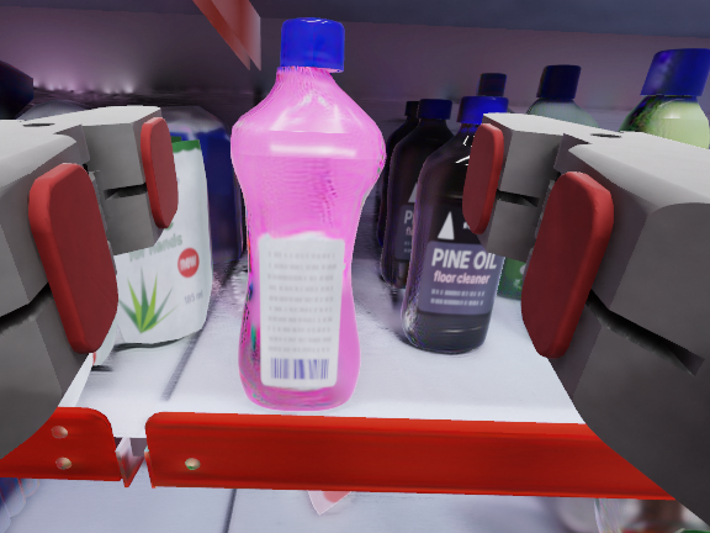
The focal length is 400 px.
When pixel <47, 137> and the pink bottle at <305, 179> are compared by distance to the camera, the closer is pixel <47, 137>.
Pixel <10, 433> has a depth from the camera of 5.1 cm.
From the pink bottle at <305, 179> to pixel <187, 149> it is 15.0 cm.
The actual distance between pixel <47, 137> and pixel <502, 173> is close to 10.4 cm.
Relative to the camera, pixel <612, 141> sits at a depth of 8.4 cm.
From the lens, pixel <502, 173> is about 11.1 cm away.
